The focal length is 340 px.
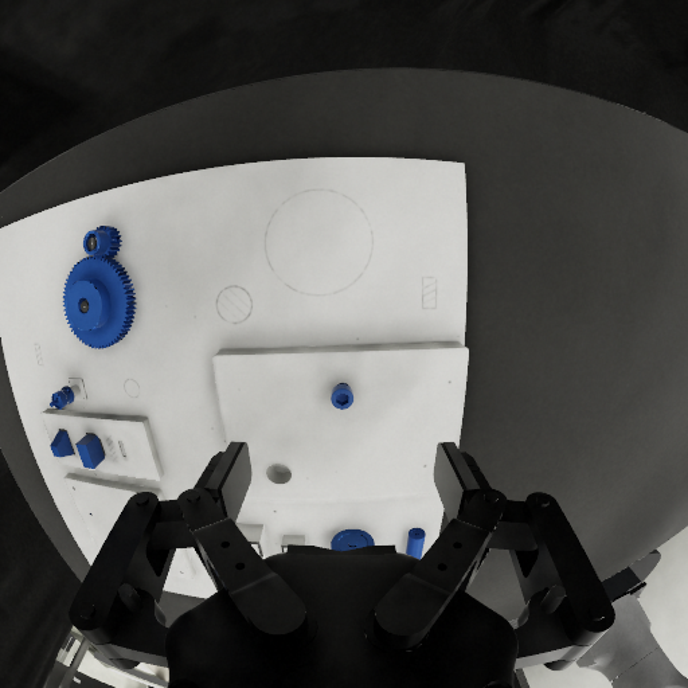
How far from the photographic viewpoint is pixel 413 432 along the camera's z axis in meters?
0.20

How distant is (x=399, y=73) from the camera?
164 mm

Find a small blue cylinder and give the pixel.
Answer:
(337, 393)

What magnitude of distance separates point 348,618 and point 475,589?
13.06 inches

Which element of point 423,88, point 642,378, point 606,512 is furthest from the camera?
point 606,512

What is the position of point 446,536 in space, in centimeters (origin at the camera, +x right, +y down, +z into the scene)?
(2.8, 5.2, 7.8)

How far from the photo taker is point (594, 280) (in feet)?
0.66

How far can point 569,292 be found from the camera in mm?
203

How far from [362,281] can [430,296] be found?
4.2cm

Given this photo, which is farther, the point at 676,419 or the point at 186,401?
the point at 676,419

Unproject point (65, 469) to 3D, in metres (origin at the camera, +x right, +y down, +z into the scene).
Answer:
(-0.259, 0.117, 0.221)

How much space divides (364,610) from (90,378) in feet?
0.79

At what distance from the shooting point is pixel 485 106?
170 mm

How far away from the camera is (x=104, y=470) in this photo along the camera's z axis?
0.21 m

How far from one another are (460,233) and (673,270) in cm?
23.8

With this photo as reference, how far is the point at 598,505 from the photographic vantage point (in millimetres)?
260

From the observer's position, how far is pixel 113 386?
0.20 m

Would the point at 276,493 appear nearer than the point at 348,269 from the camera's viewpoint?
No
